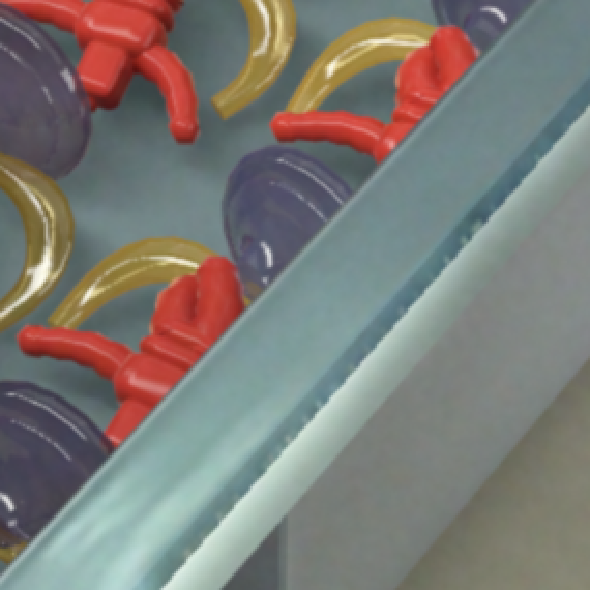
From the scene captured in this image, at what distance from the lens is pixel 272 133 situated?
0.69 meters

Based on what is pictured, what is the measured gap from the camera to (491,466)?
0.66m

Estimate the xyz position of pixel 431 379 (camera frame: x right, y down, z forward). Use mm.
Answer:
(22, 14, 607)

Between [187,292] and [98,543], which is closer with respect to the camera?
[98,543]

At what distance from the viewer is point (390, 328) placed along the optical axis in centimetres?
52.8

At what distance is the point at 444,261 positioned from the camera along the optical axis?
21.13 inches

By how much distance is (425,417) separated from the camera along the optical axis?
0.61m

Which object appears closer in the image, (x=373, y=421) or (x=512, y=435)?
(x=373, y=421)

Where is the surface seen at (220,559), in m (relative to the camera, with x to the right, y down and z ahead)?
(-0.010, 0.037, 0.511)

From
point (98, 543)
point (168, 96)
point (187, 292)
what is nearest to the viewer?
point (98, 543)

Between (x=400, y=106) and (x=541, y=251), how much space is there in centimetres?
5.4

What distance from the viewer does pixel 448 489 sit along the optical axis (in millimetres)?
641

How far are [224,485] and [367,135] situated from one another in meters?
0.17

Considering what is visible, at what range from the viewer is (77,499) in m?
0.50

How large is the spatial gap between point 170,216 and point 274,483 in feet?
0.55

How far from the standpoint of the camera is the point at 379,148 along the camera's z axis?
0.67 meters

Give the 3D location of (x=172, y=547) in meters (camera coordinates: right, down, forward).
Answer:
(-0.016, 0.034, 0.499)

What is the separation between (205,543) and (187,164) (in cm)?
19.1

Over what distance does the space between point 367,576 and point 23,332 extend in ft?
0.24

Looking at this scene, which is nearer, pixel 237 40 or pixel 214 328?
pixel 214 328

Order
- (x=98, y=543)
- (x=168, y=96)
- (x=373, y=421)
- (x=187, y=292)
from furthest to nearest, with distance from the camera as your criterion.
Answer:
(x=168, y=96) → (x=187, y=292) → (x=373, y=421) → (x=98, y=543)

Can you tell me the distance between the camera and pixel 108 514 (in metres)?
0.50

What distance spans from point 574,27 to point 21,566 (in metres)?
0.13
